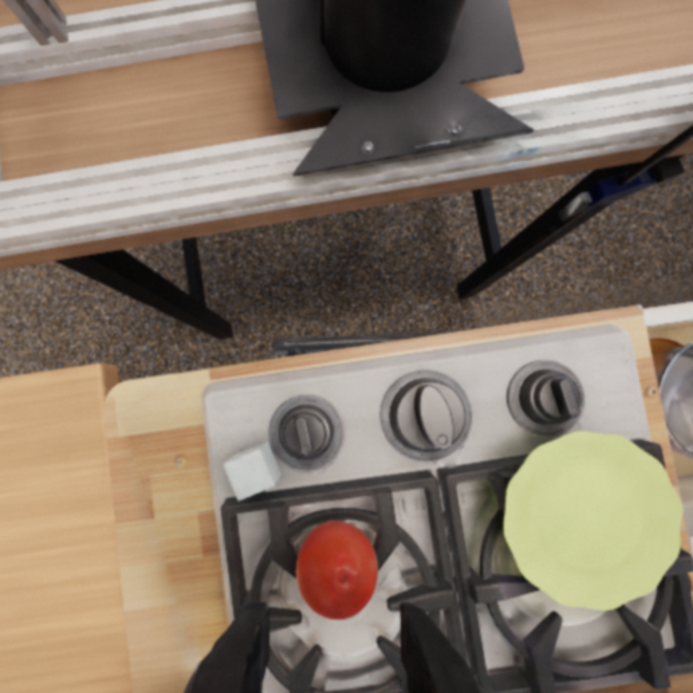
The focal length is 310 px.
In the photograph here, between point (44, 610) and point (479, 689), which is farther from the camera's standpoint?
point (44, 610)

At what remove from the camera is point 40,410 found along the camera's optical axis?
8.79 inches

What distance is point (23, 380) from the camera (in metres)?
0.226

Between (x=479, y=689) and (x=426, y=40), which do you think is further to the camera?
(x=426, y=40)

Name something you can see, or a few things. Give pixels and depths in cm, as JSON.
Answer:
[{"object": "yellow green plate", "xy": [571, 530], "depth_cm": 17.2}, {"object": "red tomato", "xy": [335, 586], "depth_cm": 13.7}, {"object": "pale cube", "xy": [254, 464], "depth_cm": 16.7}, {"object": "stove knob", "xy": [304, 444], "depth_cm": 17.3}]

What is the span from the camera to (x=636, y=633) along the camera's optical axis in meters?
0.172

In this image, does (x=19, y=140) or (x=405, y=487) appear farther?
(x=19, y=140)

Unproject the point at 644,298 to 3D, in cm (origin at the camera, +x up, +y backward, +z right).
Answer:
(10.2, -82.0, 71.2)

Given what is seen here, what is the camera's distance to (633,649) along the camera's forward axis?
0.573ft

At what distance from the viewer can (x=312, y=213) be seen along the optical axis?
25.5 centimetres

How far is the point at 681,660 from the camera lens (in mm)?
181

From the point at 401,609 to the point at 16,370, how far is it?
1.019 meters

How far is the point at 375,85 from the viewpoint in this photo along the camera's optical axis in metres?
0.209

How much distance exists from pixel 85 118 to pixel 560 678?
0.496 meters

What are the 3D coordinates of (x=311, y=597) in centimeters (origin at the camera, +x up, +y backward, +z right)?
(-12.6, -13.9, -1.9)

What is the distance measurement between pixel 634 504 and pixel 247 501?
22.5 centimetres

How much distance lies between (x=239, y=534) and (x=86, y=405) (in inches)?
6.41

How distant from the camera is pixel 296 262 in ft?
2.565
